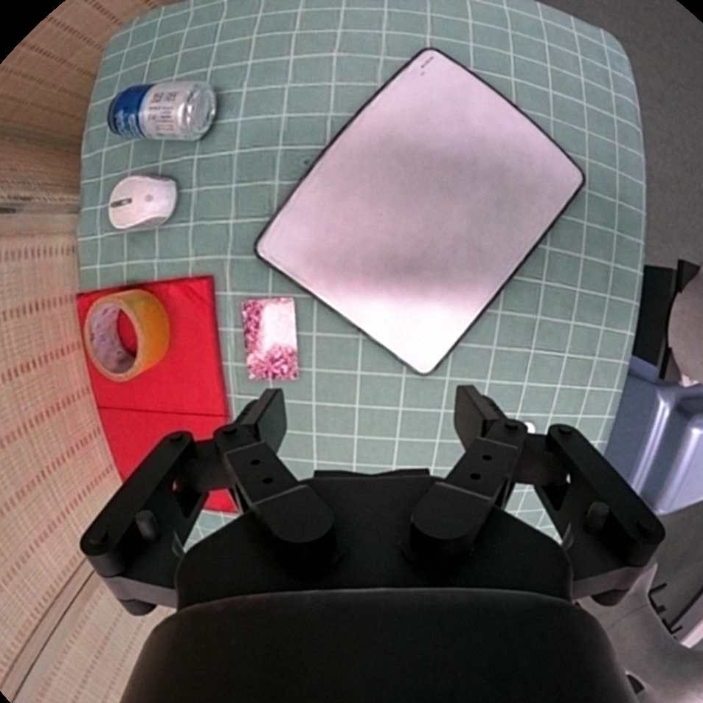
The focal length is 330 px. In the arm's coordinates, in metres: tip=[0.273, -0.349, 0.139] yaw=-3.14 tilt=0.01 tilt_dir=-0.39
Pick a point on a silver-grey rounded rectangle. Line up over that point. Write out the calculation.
Silver-grey rounded rectangle: pixel (406, 190)
Going straight down, the gripper lands at: (370, 325)
Error right in the image ≈ 0.036 m
Error up in the image ≈ 0.134 m
Image right, in the arm's axes = (cos(yaw), sin(yaw)) = (cos(-3.14), sin(-3.14)) = (-1.000, -0.002)
Image up, in the arm's axes = (-sin(yaw), cos(yaw)) = (0.002, -1.000)
Move = error right · image right + error up · image up = 0.036 · (-1.000, -0.002) + 0.134 · (0.002, -1.000) = (-0.036, -0.134) m
New position = tip + move = (0.273, -0.349) + (-0.036, -0.134) = (0.237, -0.483) m
Length of the move = √((-0.036)² + (-0.134)²) = 0.139 m
Lined up before moving (within 0.02 m)? 0.139 ≥ 0.02, so no
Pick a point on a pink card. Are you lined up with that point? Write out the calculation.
Pink card: pixel (259, 315)
Going straight down, the gripper lands at: (370, 325)
Error right in the image ≈ -0.114 m
Error up in the image ≈ 0.014 m
Image right, in the arm's axes = (cos(yaw), sin(yaw)) = (cos(-3.14), sin(-3.14)) = (-1.000, -0.002)
Image up, in the arm's axes = (-sin(yaw), cos(yaw)) = (0.002, -1.000)
Move = error right · image right + error up · image up = -0.114 · (-1.000, -0.002) + 0.014 · (0.002, -1.000) = (0.114, -0.014) m
New position = tip + move = (0.273, -0.349) + (0.114, -0.014) = (0.387, -0.363) m
Length of the move = √(0.114² + (-0.014)²) = 0.115 m
Lined up (within 0.02 m)? 0.115 ≥ 0.02, so no
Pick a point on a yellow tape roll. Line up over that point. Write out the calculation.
Yellow tape roll: pixel (111, 347)
Going straight down, the gripper lands at: (370, 325)
Error right in the image ≈ -0.309 m
Error up in the image ≈ -0.004 m
Image right, in the arm's axes = (cos(yaw), sin(yaw)) = (cos(-3.14), sin(-3.14)) = (-1.000, -0.002)
Image up, in the arm's axes = (-sin(yaw), cos(yaw)) = (0.002, -1.000)
Move = error right · image right + error up · image up = -0.309 · (-1.000, -0.002) + (-0.004) · (0.002, -1.000) = (0.309, 0.005) m
New position = tip + move = (0.273, -0.349) + (0.309, 0.005) = (0.582, -0.344) m
Length of the move = √(0.309² + 0.005²) = 0.309 m
Lined up before moving (within 0.02 m)? 0.309 ≥ 0.02, so no
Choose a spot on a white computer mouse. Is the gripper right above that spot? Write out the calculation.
White computer mouse: pixel (150, 195)
Going straight down, the gripper lands at: (370, 325)
Error right in the image ≈ -0.222 m
Error up in the image ≈ 0.156 m
Image right, in the arm's axes = (cos(yaw), sin(yaw)) = (cos(-3.14), sin(-3.14)) = (-1.000, -0.002)
Image up, in the arm's axes = (-sin(yaw), cos(yaw)) = (0.002, -1.000)
Move = error right · image right + error up · image up = -0.222 · (-1.000, -0.002) + 0.156 · (0.002, -1.000) = (0.222, -0.156) m
New position = tip + move = (0.273, -0.349) + (0.222, -0.156) = (0.495, -0.505) m
Length of the move = √(0.222² + (-0.156)²) = 0.271 m
Lined up (within 0.02 m)? 0.271 ≥ 0.02, so no
